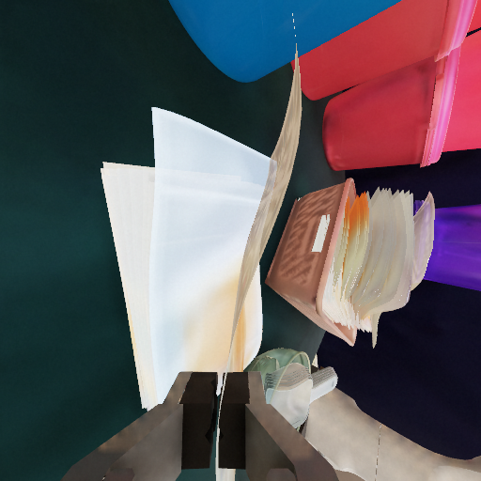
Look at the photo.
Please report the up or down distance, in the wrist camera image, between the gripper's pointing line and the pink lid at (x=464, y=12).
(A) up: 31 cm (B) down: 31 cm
(A) up: 31 cm
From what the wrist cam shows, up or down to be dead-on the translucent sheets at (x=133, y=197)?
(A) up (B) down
(A) up
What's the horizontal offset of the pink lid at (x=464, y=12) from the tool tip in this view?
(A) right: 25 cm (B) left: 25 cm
(A) right: 25 cm
